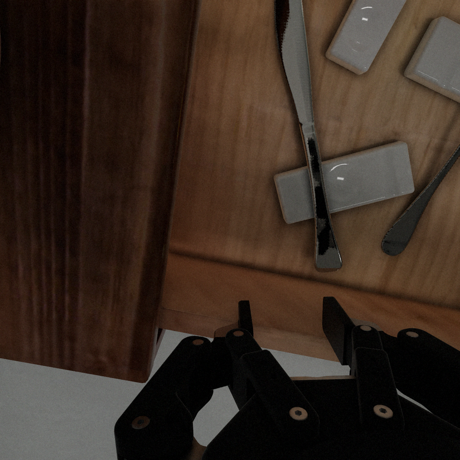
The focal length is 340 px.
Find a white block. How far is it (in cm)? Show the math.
Pixel: (365, 168)
Endpoints: (361, 151), (374, 202)
Size in pixels = sqrt((374 - 361)^2 + (202 - 151)^2) = 53 px
Physical size ≈ 3.9 cm
Depth = focal length * physical size / size in pixels = 340 * 3.9 / 53 = 25.0 cm
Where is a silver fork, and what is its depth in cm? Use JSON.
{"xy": [393, 244], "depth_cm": 28.1}
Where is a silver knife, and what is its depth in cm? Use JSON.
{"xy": [296, 82], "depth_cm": 24.1}
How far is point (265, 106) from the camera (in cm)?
25.5
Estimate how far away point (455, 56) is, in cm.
22.7
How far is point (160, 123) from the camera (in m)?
0.162
